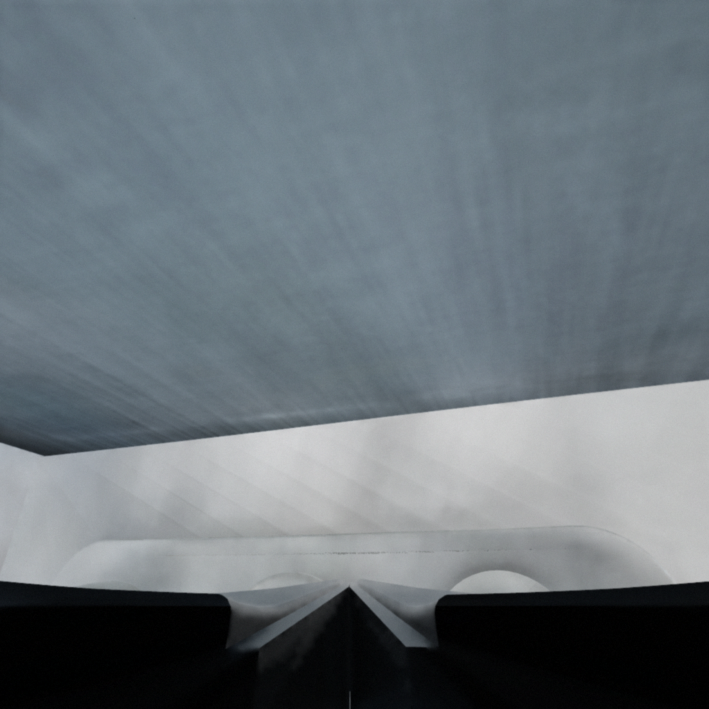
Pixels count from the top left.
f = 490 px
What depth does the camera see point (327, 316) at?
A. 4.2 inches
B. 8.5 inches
A
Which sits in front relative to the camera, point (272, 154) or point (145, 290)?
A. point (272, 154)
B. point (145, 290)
A
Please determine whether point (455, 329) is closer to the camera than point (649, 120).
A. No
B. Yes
A
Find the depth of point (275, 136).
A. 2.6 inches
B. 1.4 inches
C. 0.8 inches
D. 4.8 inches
A
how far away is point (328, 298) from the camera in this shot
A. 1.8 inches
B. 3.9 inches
B
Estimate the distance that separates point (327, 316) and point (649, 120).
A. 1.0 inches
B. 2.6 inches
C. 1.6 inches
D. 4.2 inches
B
